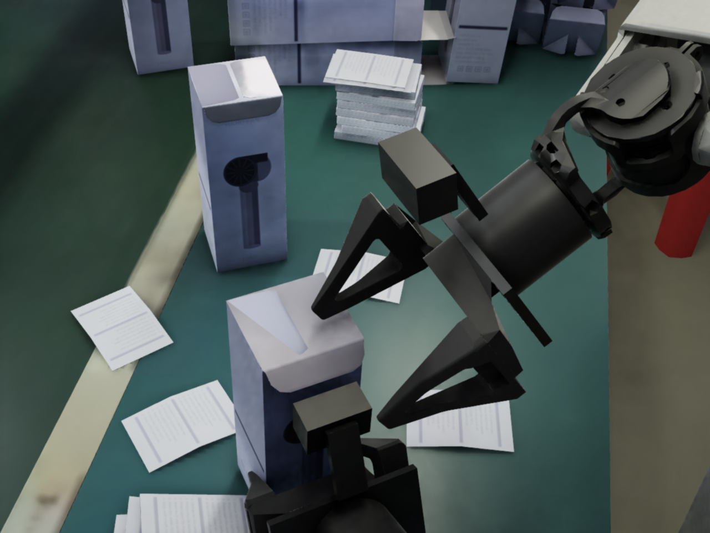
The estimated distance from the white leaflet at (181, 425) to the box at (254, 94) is 272 mm.
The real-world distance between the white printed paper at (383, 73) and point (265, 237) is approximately 245 mm.
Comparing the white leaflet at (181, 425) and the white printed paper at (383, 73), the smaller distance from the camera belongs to the white leaflet.
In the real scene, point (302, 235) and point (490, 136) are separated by 264 mm, point to point.
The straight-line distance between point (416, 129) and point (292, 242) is 452 mm.
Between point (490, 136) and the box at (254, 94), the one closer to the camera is the box at (254, 94).
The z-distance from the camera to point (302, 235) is 943 mm.
